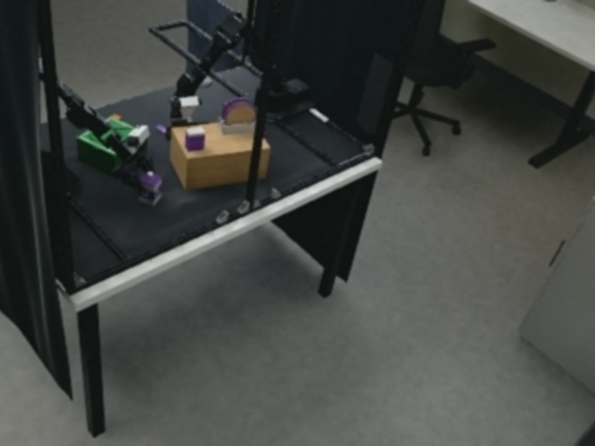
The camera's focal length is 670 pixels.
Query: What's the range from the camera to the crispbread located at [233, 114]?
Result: Approximately 7.1 feet.
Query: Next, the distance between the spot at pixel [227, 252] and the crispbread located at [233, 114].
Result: Approximately 3.3 feet.
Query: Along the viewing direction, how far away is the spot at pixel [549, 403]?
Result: Approximately 8.7 feet.
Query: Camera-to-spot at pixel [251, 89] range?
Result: Approximately 8.8 feet.
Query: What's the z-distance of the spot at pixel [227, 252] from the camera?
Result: Approximately 9.9 feet.
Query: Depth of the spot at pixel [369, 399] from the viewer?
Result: Approximately 8.4 feet.
